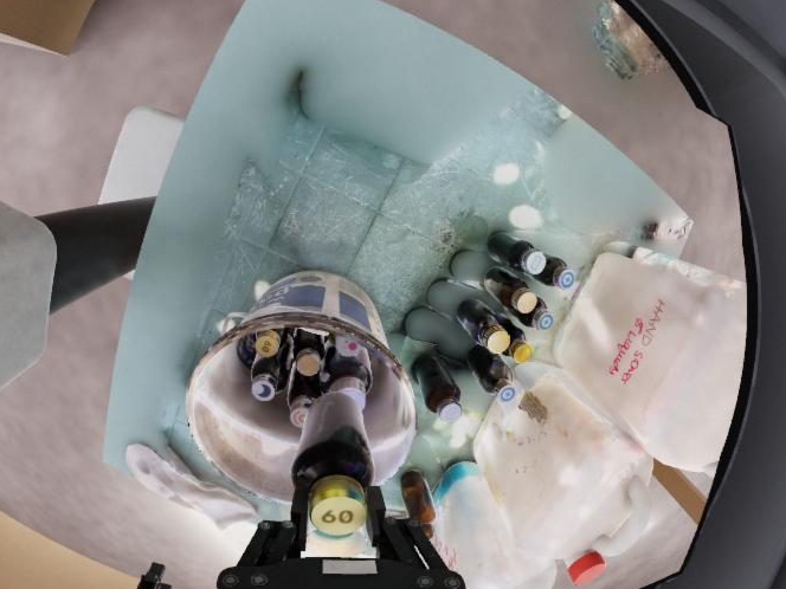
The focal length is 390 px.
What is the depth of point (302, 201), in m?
0.497
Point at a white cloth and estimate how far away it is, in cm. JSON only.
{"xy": [189, 491], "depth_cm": 60.8}
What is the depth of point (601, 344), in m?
0.451
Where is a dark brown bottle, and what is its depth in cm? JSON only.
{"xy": [437, 380], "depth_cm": 50.1}
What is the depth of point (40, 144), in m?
1.077
